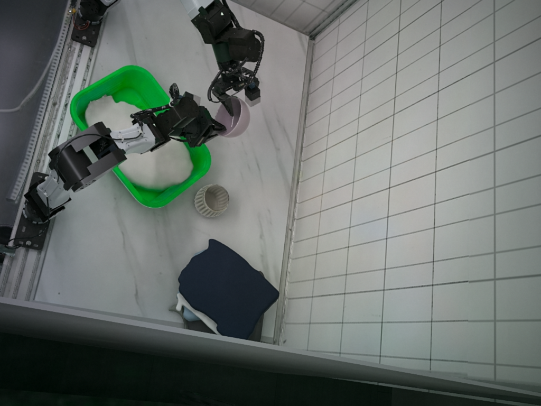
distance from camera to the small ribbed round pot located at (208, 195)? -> The camera is separated from the small ribbed round pot located at (208, 195) by 1.59 metres.
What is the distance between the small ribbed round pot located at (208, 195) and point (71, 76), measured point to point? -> A straight line from the small ribbed round pot located at (208, 195) to point (71, 76) would be 0.52 metres long.
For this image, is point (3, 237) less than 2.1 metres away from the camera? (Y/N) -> Y
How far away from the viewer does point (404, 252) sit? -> Measured from the camera, point (404, 252) is 1.23 metres away.
